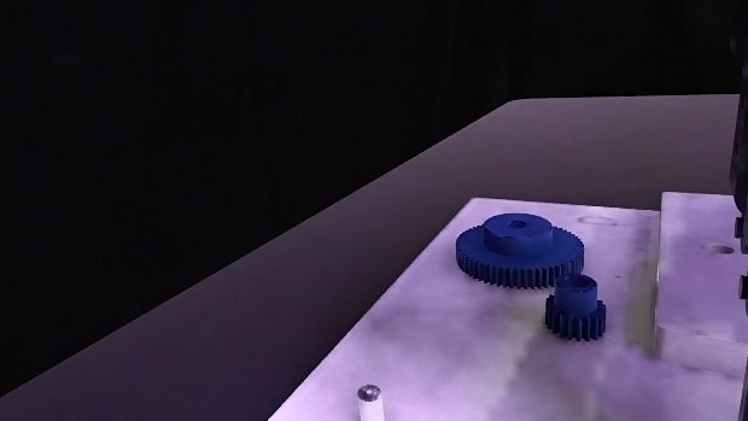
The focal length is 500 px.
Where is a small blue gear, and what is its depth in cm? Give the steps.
Position in the image: (577, 299)
Edges: (576, 274), (576, 338)
Apparent size = 338 - 274 = 64 px
Actual size: about 2.6 cm
Distance = focal length * actual size / apparent size = 500 * 2.6 / 64 = 20.3 cm
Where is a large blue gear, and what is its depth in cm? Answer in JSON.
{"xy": [515, 251], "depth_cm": 24.7}
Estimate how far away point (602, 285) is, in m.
0.232
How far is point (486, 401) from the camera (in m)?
0.174
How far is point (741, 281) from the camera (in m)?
0.104
